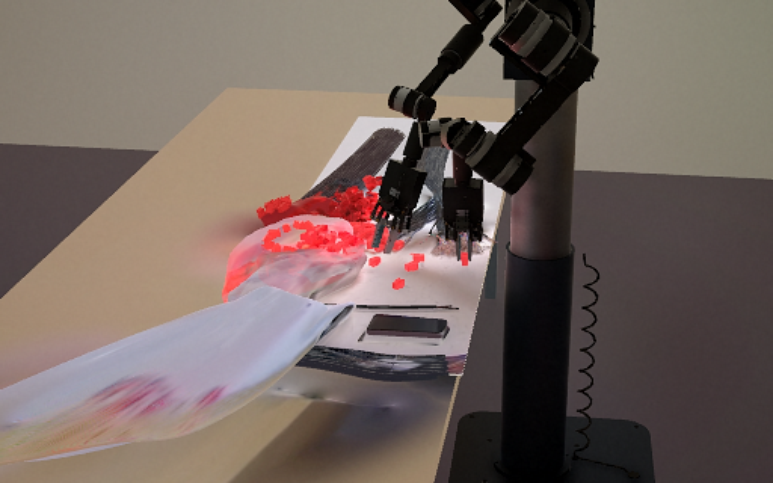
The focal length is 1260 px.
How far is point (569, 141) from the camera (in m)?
2.742
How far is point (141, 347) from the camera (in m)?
2.517
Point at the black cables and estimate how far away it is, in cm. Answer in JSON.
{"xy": [412, 364], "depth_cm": 254.0}
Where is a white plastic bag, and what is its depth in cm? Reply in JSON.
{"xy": [154, 378], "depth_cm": 241.0}
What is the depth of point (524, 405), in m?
2.963
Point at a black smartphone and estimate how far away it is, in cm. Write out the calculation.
Position in the image: (402, 323)
Edge pixels: (370, 324), (446, 328)
Apparent size = sqrt((446 - 370)**2 + (328 - 324)**2) = 76 px
True size ~ 16.6 cm
Depth = focal length * true size / apparent size = 1260 * 16.6 / 76 = 275.2 cm
